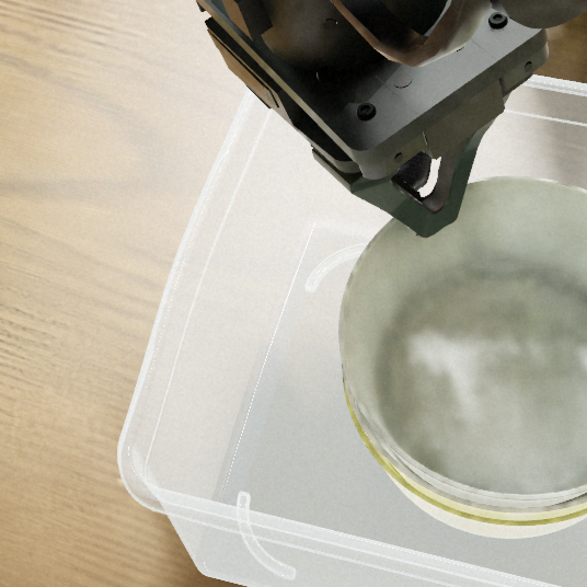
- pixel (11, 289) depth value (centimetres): 56
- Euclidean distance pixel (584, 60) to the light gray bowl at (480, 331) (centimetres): 17
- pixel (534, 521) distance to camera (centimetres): 43
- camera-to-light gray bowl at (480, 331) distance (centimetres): 49
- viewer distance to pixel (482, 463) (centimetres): 47
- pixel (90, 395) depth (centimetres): 53
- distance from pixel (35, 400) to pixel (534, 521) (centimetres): 21
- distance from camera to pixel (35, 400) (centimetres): 53
